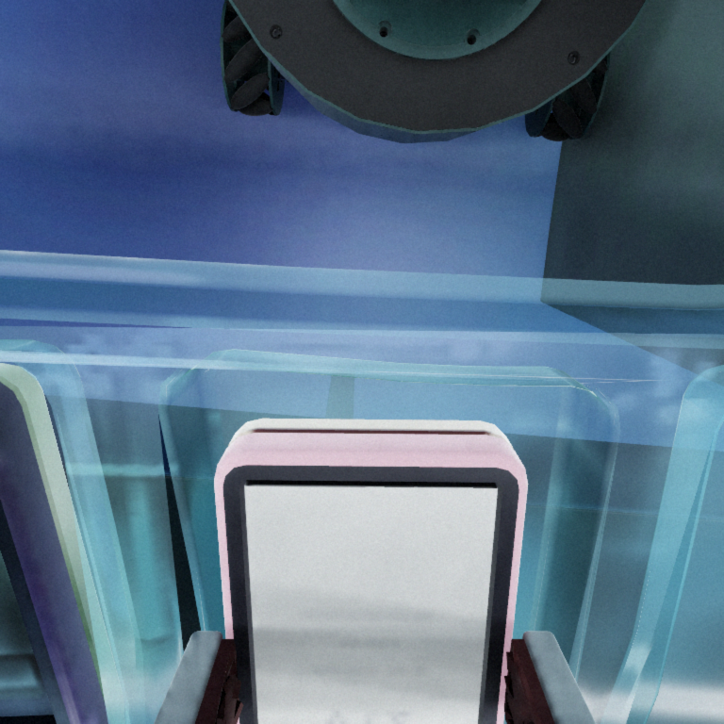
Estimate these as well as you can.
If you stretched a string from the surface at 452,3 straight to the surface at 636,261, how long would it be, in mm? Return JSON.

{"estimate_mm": 339}

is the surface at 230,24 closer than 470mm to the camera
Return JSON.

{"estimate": false}

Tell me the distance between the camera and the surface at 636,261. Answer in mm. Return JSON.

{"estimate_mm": 628}

